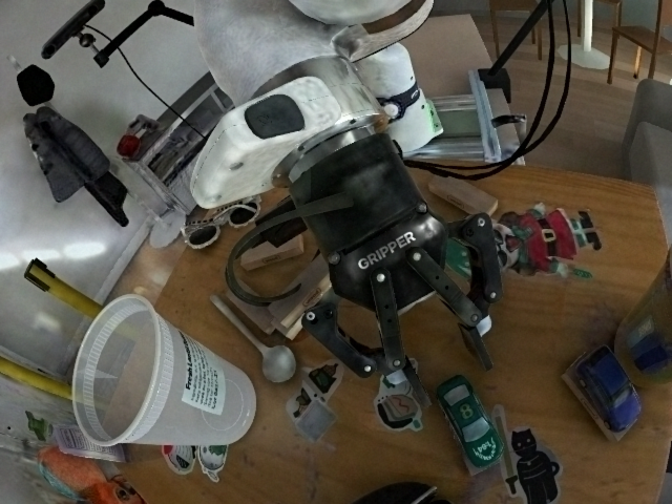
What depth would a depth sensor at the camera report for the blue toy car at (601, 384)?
15.5cm
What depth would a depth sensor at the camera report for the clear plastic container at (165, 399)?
16.9cm
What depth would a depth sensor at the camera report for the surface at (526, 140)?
23.4cm
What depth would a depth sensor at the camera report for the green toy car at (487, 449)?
17.1cm
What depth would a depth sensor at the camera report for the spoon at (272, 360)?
29.6cm
